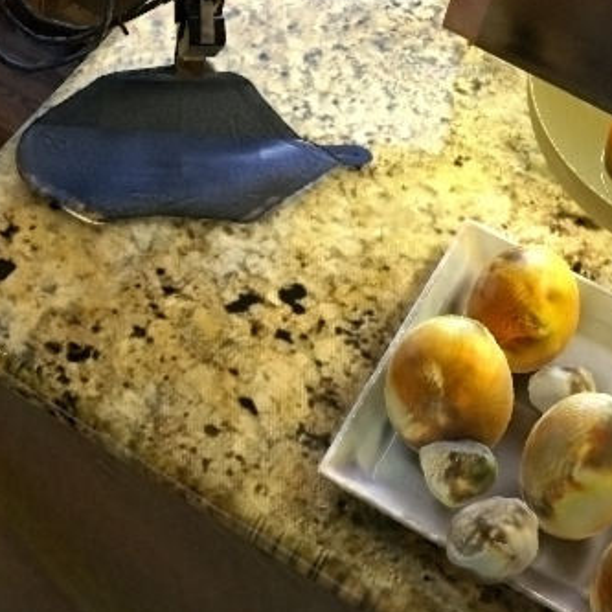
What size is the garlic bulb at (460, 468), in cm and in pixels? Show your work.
Physical size ≈ 5.1 cm
Endpoints: (426, 481), (494, 457)
Size in pixels = sqrt((494 - 426)^2 + (481 - 457)^2) = 72 px
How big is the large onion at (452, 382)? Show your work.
Physical size ≈ 8.9 cm
Endpoints: (386, 386), (512, 380)
Size in pixels = sqrt((512 - 386)^2 + (386 - 380)^2) = 126 px
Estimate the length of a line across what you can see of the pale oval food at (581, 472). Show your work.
Physical size ≈ 9.9 cm
Endpoints: (581, 393), (581, 538)
Size in pixels = 538 - 393 = 145 px
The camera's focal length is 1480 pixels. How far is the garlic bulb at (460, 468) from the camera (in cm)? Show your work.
Distance from the camera = focal length * physical size / size in pixels = 1480 * 5.1 / 72 = 104.8 cm
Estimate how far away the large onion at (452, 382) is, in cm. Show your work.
Distance from the camera = focal length * physical size / size in pixels = 1480 * 8.9 / 126 = 104.5 cm
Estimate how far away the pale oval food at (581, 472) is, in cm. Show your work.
Distance from the camera = focal length * physical size / size in pixels = 1480 * 9.9 / 145 = 101.0 cm
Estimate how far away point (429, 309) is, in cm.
113.3
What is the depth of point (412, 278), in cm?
118.0
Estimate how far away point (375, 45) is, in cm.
133.2
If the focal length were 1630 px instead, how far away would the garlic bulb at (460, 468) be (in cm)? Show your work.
Distance from the camera = focal length * physical size / size in pixels = 1630 * 5.1 / 72 = 115.5 cm
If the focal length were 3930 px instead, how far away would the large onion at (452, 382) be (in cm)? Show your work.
Distance from the camera = focal length * physical size / size in pixels = 3930 * 8.9 / 126 = 277.6 cm
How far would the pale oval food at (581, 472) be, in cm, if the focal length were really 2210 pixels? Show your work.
Distance from the camera = focal length * physical size / size in pixels = 2210 * 9.9 / 145 = 150.9 cm
